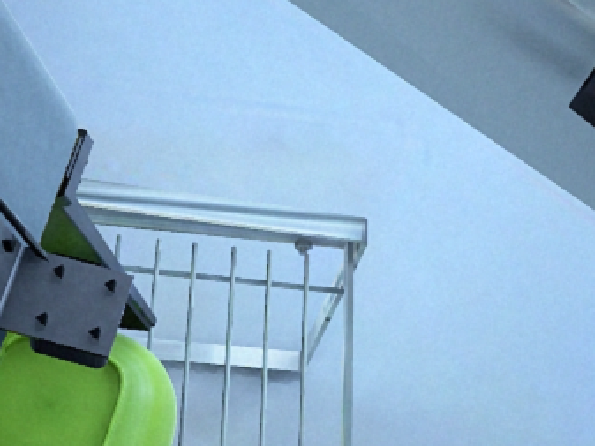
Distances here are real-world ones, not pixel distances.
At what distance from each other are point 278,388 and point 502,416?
0.417ft

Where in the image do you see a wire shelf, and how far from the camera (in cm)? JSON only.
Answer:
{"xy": [241, 221], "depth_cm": 54.8}

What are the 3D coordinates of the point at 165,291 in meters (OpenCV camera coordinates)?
(-0.074, 0.038, 0.718)

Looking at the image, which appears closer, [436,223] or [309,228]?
[309,228]

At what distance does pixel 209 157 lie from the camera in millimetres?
760

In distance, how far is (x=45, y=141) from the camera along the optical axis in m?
0.402

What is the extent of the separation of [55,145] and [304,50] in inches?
16.32

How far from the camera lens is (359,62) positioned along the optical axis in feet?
2.653

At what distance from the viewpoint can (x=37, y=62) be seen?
0.398 meters

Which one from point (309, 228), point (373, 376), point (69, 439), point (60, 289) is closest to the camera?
point (60, 289)

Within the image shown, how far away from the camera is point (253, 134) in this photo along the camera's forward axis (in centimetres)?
77.2

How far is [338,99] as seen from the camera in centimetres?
79.4

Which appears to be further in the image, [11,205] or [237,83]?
[237,83]

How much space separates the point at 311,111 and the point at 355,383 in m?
0.175

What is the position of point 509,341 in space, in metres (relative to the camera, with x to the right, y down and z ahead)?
(0.122, 0.068, 0.740)

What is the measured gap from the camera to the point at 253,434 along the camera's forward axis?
68.9 centimetres

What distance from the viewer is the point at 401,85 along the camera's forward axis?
2.646ft

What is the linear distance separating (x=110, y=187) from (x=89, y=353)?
177mm
